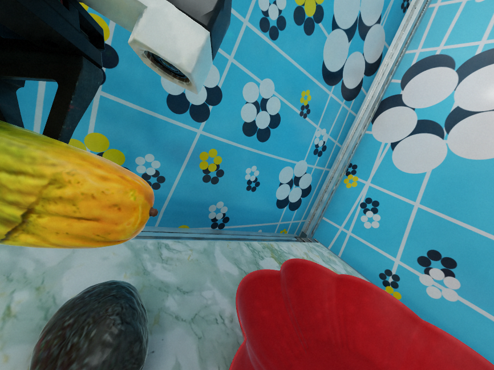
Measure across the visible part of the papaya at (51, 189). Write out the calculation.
Real size: about 4.6 cm
Endpoints: (38, 247), (62, 142)
Apparent size = sqrt((62 - 38)^2 + (247 - 142)^2) = 108 px
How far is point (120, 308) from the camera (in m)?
0.12
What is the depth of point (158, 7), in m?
0.07
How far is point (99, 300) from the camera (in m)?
0.12
